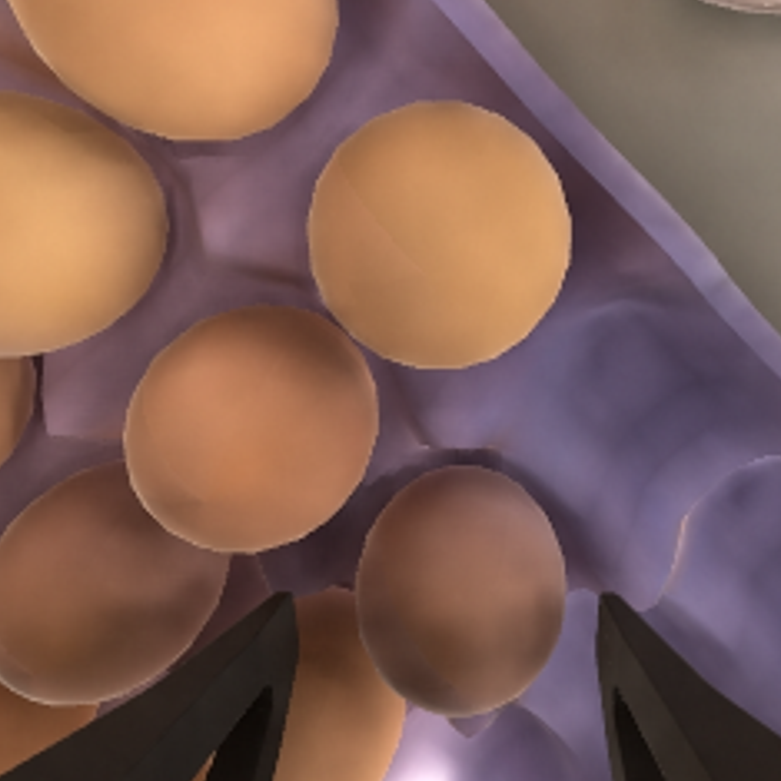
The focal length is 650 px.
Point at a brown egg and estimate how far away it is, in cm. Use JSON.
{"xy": [473, 553], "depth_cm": 11.3}
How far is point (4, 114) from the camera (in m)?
0.09
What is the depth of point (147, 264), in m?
0.11
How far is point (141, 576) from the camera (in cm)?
11.6
